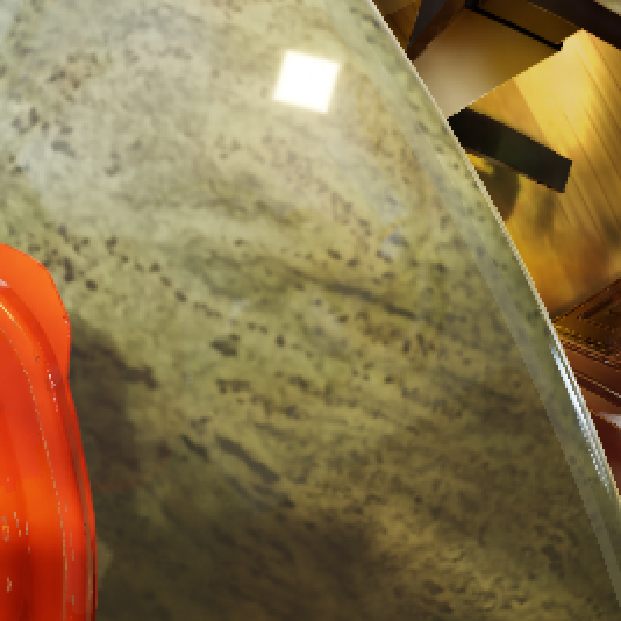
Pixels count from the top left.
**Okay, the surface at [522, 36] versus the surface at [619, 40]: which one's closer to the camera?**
the surface at [619, 40]

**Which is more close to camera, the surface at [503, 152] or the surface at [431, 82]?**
the surface at [431, 82]

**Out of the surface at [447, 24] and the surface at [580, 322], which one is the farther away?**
the surface at [580, 322]

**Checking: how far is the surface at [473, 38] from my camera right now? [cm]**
58.0 cm

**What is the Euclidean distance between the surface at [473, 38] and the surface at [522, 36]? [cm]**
6.6 cm

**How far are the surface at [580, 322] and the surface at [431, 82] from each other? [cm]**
50.1 cm

